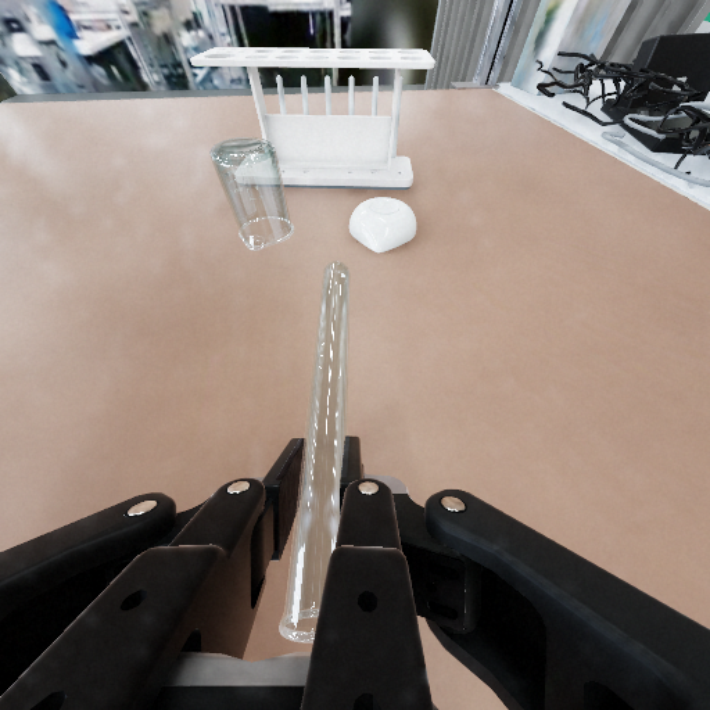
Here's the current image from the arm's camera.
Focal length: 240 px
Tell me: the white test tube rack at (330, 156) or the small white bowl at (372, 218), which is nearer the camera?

the small white bowl

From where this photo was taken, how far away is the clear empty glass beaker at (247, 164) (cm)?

~18.0 centimetres

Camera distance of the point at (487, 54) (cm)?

~53.6 centimetres

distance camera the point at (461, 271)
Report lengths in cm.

~21.5 centimetres

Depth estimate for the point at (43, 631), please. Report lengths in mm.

~44 millimetres

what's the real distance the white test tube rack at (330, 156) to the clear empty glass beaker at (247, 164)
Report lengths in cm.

~16.1 centimetres

